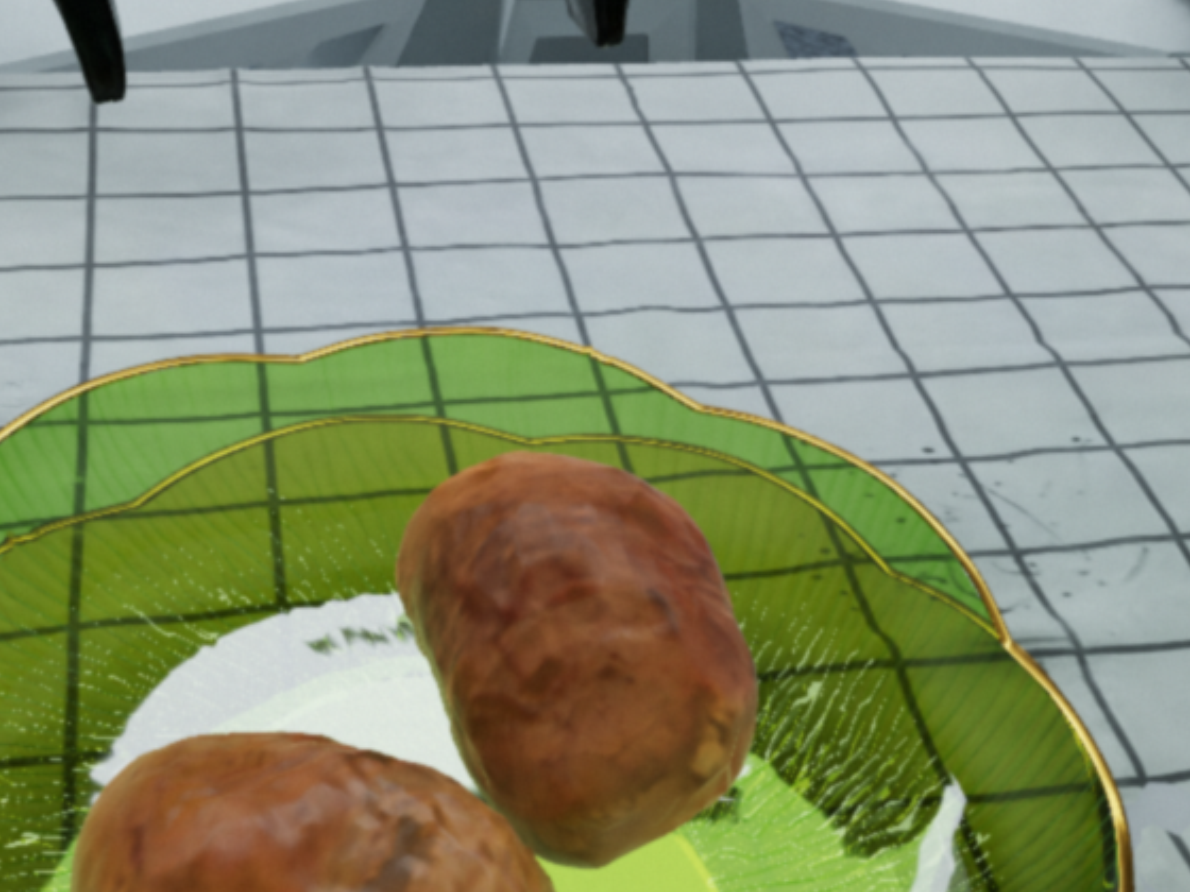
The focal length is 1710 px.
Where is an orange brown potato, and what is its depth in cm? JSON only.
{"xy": [536, 627], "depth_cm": 31.0}
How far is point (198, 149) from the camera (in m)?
0.570
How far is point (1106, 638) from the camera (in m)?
0.426
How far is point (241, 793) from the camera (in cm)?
26.9
